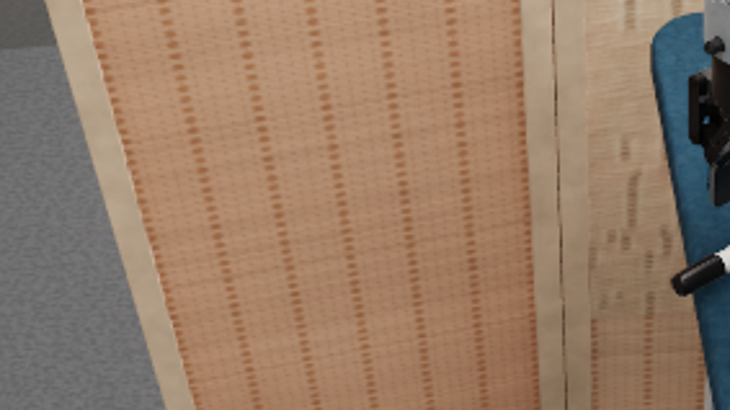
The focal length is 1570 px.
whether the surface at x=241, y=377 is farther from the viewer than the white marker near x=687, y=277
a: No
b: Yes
b

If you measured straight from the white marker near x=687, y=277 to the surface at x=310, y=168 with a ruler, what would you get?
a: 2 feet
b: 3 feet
a

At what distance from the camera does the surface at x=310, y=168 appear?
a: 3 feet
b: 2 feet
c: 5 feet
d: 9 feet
c

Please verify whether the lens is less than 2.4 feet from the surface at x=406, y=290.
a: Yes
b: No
b

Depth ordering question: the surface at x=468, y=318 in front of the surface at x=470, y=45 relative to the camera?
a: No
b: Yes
a

